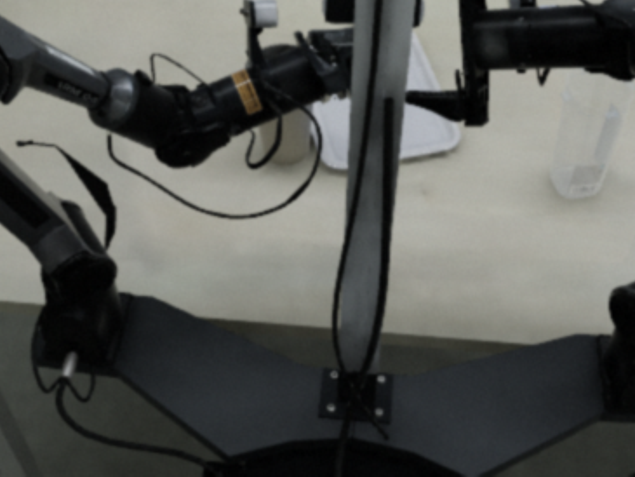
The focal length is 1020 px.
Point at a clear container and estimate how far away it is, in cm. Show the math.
Location: (580, 131)
Endpoints: (558, 125), (615, 145)
Size in the image = sqrt((615 - 558)**2 + (145 - 125)**2) = 60 px
True size ~ 7.3 cm
Distance = focal length * true size / size in the image = 1020 * 7.3 / 60 = 124.1 cm
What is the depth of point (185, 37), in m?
1.515
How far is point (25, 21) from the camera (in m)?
1.539
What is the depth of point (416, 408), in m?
1.078
